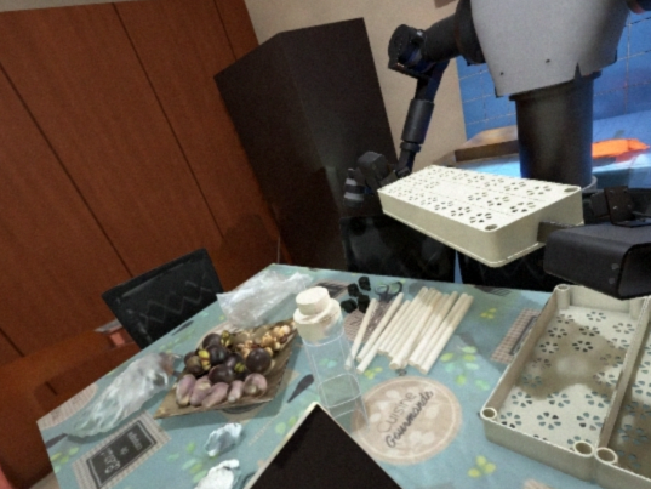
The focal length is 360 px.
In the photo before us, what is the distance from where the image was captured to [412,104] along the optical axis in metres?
1.25

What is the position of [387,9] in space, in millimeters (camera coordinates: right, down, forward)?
(314, -1189, 2005)

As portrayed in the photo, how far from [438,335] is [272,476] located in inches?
17.72

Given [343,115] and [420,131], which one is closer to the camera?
[420,131]

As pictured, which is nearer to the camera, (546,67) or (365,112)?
(546,67)

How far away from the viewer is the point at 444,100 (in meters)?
2.02

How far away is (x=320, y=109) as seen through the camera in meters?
1.81

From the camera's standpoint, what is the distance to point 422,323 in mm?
742

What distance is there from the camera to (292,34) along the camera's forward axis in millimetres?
1692

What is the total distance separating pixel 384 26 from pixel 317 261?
1.33m

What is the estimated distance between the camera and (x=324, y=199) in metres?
1.95

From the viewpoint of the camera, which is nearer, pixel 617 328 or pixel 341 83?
pixel 617 328

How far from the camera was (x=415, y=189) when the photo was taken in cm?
66.7

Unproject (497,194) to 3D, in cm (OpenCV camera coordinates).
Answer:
(23.9, -6.6, 51.3)

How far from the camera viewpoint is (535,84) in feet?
2.77

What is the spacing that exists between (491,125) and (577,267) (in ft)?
6.02

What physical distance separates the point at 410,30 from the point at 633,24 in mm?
1017
